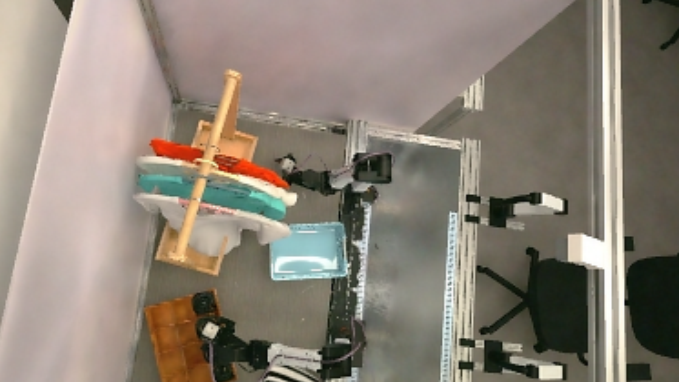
<question>The light blue plastic basket at pixel (306, 253) and the wooden clothes rack at pixel (230, 137): distance? Answer in a sentence.</question>
<answer>The real-world distance between the light blue plastic basket at pixel (306, 253) and the wooden clothes rack at pixel (230, 137) is approximately 1.8 ft.</answer>
<question>Pixel (208, 326) from pixel (275, 202), distance? Answer in a sentence.</question>
<answer>The distance from pixel (208, 326) to pixel (275, 202) is 1.5 ft.</answer>
<question>The light blue plastic basket at pixel (306, 253) — depth? Answer in a sentence.</question>
<answer>Seen from the camera, the light blue plastic basket at pixel (306, 253) lies at a depth of 5.5 ft.</answer>
<question>Tell me the distance from the camera to the wooden clothes rack at pixel (230, 137). Answer in a sentence.</question>
<answer>The wooden clothes rack at pixel (230, 137) sits 5.4 ft from the camera.</answer>
